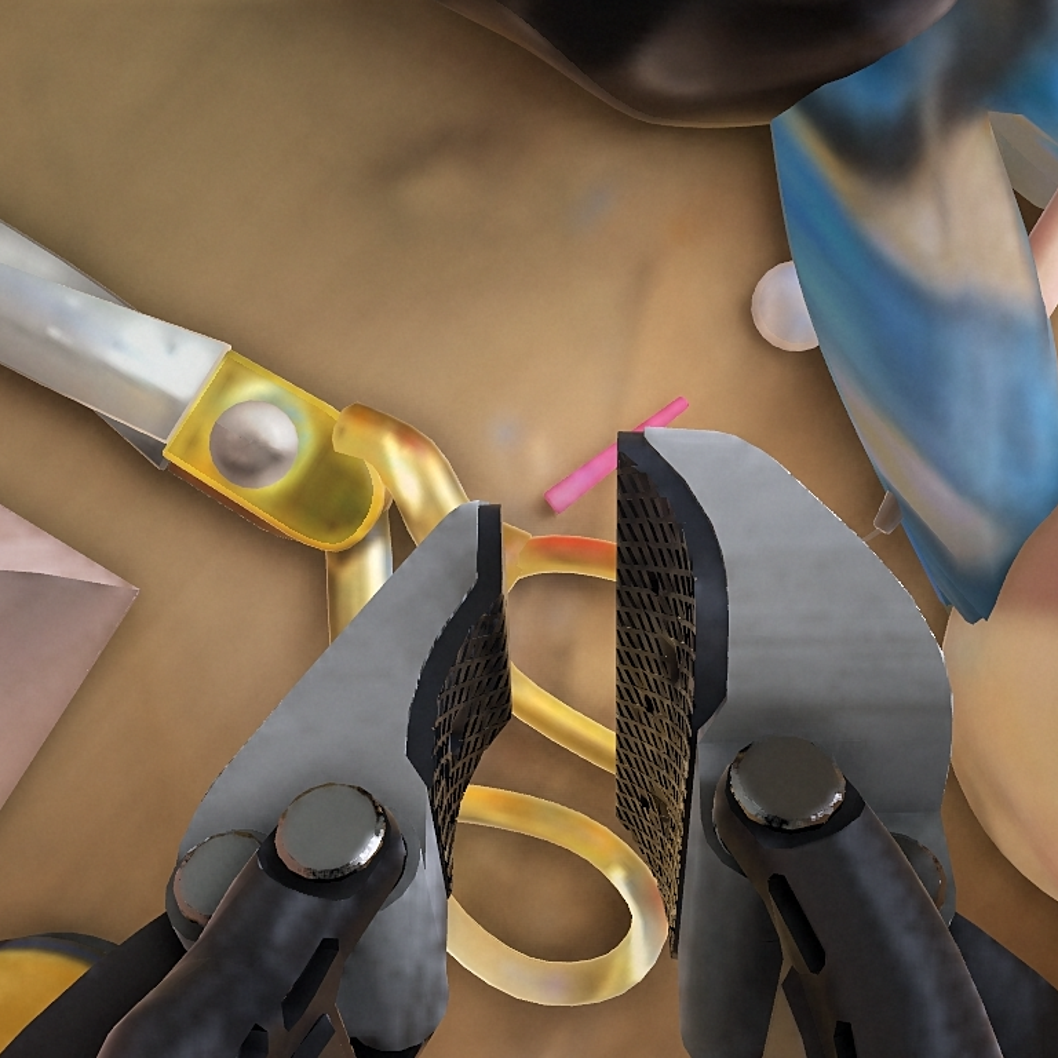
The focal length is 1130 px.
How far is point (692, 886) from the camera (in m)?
0.093
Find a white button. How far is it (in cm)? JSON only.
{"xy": [784, 292], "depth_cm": 18.5}
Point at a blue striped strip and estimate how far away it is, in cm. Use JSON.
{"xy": [1046, 97], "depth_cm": 16.8}
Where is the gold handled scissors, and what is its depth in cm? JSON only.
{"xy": [51, 313], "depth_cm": 18.0}
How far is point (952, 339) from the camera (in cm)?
16.6
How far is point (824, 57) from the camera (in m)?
0.159
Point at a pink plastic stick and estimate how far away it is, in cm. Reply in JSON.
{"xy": [590, 473], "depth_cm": 18.4}
